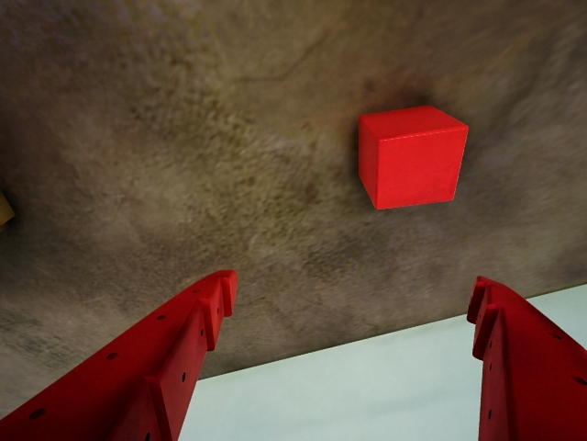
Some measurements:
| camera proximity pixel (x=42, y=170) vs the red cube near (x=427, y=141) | The red cube near (x=427, y=141). |
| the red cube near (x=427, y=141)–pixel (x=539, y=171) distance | 107 millimeters. |
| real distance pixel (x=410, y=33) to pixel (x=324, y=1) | 42 millimeters. |
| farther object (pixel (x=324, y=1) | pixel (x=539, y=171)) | Pixel (x=539, y=171). |
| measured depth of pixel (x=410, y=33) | 130 millimeters. |
